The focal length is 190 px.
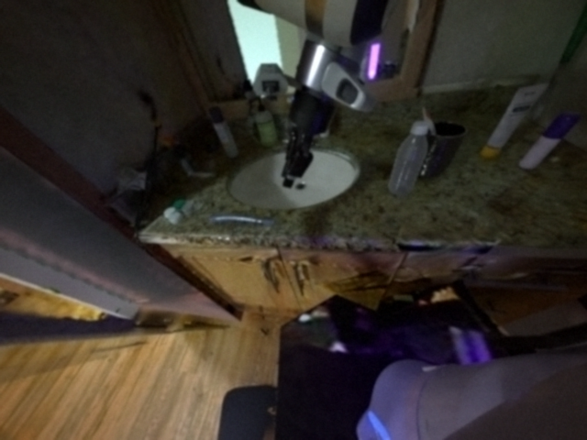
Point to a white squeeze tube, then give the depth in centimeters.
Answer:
(520, 101), 40.8 centimeters

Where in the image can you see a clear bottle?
[404, 186]

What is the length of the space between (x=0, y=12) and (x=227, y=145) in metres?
0.450

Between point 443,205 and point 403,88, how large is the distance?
472 mm

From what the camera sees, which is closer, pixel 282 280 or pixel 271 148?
pixel 282 280

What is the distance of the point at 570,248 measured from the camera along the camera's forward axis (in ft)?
1.034

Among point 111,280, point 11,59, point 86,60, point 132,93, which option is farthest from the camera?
point 111,280

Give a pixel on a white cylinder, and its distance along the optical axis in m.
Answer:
(535,152), 0.425 m

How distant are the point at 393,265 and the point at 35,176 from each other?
0.768 metres

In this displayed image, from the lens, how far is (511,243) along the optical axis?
335 millimetres

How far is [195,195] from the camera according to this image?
58.5 centimetres

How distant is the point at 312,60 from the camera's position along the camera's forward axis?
251mm

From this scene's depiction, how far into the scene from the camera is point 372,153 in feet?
1.946

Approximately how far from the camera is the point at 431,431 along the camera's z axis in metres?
0.137

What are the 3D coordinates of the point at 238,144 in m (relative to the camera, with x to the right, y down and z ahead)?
(-0.232, -0.322, 0.792)

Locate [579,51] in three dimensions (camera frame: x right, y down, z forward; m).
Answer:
(0.815, -0.480, 0.531)

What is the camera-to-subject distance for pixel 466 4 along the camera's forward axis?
497mm

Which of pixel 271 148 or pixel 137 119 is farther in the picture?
pixel 271 148

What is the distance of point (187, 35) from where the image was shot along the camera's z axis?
60.9 cm

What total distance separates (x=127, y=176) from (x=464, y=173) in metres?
0.868
